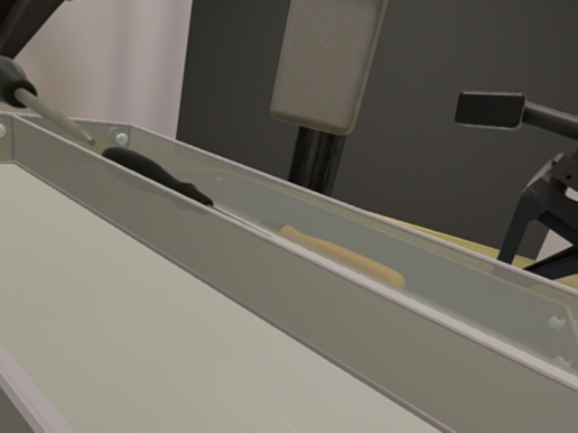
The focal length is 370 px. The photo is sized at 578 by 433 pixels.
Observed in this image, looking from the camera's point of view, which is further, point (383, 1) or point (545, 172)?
point (383, 1)

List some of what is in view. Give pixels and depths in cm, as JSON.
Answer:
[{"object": "black screwdriver", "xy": [12, 73], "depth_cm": 8.8}]

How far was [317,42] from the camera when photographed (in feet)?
2.243

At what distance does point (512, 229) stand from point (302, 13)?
582 millimetres

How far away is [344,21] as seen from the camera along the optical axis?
2.170ft

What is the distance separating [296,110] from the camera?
724 millimetres

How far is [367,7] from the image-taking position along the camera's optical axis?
64.5 centimetres

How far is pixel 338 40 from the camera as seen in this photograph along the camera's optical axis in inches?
26.45

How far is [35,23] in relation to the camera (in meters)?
0.122

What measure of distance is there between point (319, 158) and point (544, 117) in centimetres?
62.6

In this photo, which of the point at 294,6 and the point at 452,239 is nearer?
the point at 452,239

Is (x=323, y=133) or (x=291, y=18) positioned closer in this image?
(x=291, y=18)

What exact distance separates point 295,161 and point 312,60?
9.47 inches

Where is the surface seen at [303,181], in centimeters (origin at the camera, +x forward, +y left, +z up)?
(87.5, -3.5, 8.2)

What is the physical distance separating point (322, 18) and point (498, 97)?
51.0cm

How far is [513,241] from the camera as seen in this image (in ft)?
0.865

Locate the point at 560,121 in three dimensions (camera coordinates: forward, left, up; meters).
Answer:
(0.246, -0.180, 0.063)

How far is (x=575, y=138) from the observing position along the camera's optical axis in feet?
0.805
